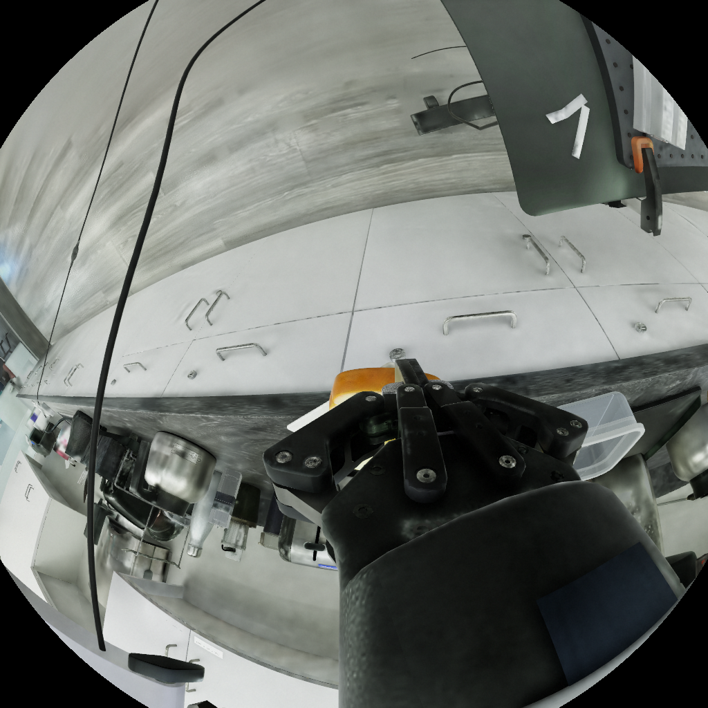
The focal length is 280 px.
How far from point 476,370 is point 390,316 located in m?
0.169

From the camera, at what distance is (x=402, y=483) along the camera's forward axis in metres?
0.075

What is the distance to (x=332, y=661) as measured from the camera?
17.50 inches

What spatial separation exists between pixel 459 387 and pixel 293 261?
565 millimetres

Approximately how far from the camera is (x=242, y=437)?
437 millimetres

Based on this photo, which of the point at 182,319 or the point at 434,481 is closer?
the point at 434,481

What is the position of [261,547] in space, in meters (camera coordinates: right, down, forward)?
(-0.318, 0.661, 0.770)

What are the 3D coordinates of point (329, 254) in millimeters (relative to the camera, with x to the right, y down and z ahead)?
(-61, -250, 674)

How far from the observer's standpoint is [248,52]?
0.497 metres

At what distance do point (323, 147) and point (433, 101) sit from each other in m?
0.399

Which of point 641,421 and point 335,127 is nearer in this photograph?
point 641,421

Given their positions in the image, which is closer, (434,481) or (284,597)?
(434,481)

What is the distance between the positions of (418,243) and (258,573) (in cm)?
109.3

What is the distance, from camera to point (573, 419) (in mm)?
87

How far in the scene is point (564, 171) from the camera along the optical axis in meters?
0.183

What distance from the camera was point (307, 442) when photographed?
91mm

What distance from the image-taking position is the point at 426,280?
1.592 ft

